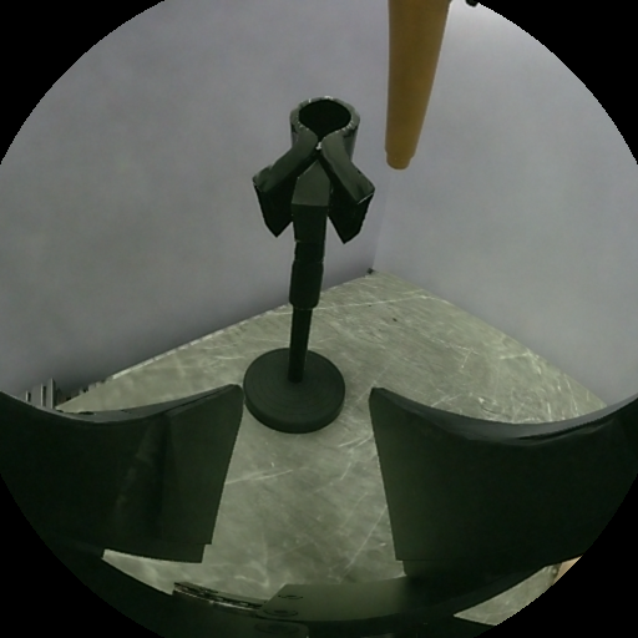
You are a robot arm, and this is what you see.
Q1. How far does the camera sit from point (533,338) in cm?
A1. About 40 centimetres from the camera.

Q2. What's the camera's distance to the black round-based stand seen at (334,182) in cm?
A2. About 13 centimetres.

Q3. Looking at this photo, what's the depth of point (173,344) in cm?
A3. Depth: 32 centimetres.

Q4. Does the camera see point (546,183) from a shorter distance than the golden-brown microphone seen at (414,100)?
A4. No

